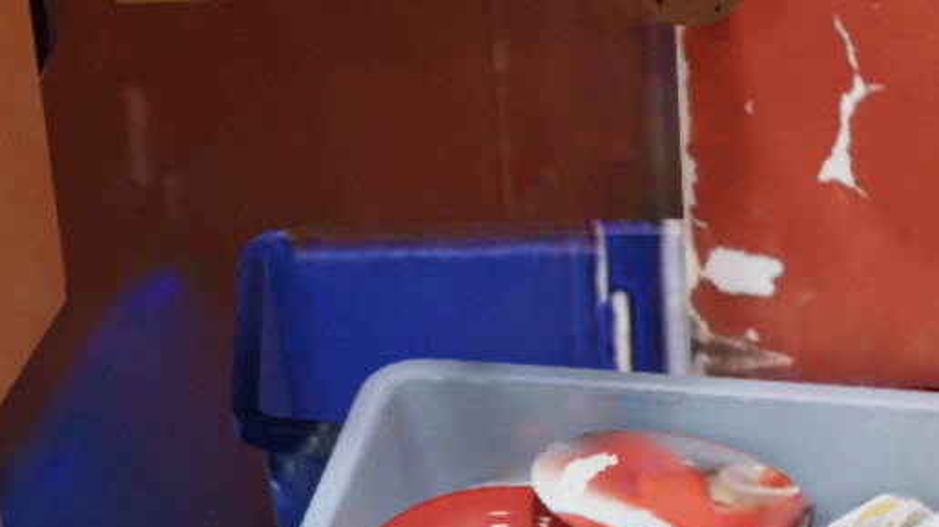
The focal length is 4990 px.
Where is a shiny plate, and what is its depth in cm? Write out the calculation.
Pixel: (629, 478)
Edges: (532, 468), (807, 523)
Size in the image = √((807 - 532)² + (523 - 468)²) = 280 px
Actual size ≈ 17.7 cm
Depth = focal length × actual size / size in the image = 4990 × 17.7 / 280 = 315.4 cm
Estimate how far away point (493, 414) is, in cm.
325.9
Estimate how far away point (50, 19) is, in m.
2.72
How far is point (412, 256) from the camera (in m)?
3.60
